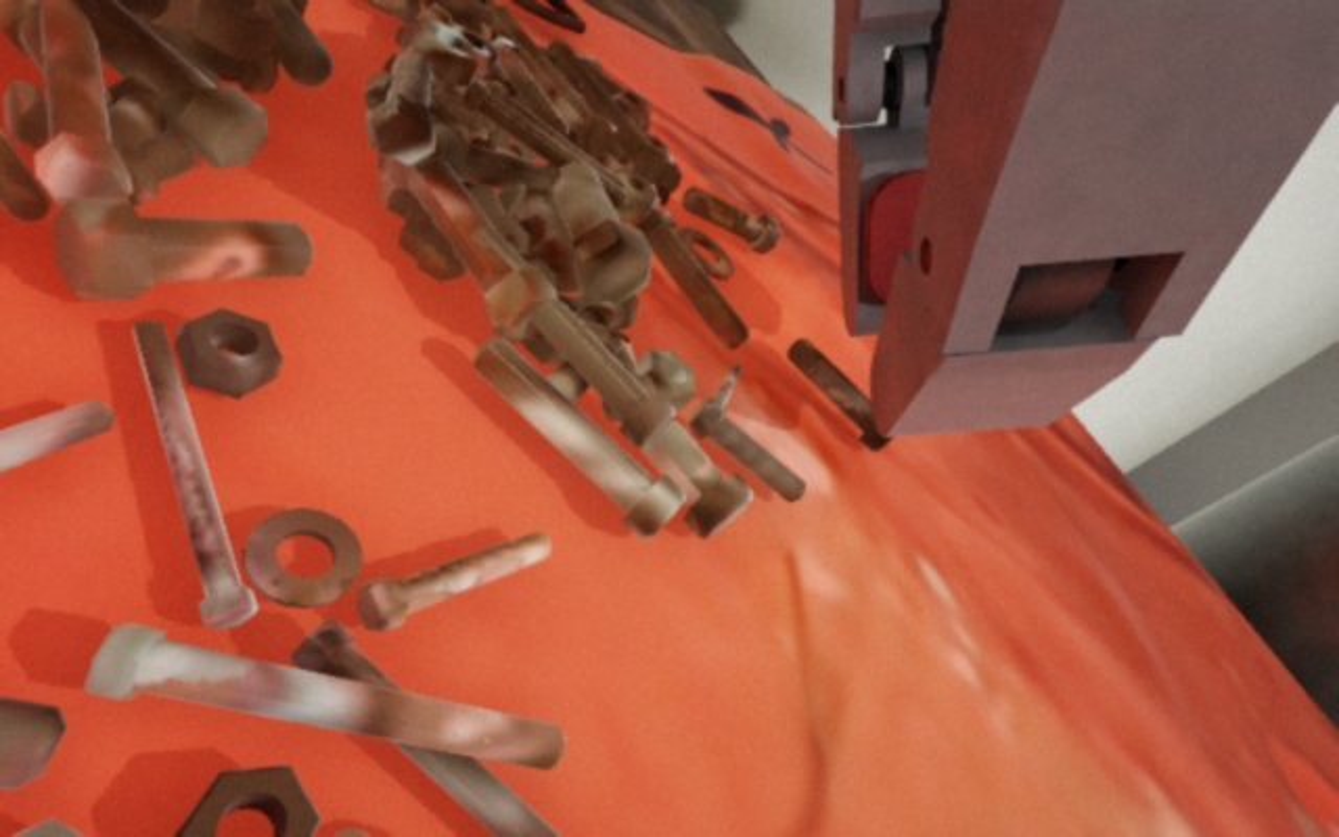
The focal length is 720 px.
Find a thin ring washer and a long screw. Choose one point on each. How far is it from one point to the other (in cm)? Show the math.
Thin ring washer: pixel (266, 532), depth ≈ 7.7 cm
Long screw: pixel (507, 735), depth ≈ 7.0 cm
Offset in the image plane ≈ 3.3 cm
Depth offset = 7.7 − 7.0 = 0.7 cm
Distance = √(offset in the image plane² + depth offset²) = √(3.3² + 0.7²) = 3.4 cm
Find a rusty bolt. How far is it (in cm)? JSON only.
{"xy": [118, 266], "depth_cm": 8.1}
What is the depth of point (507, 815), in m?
0.071
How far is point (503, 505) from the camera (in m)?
0.104
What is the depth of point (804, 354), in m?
0.178
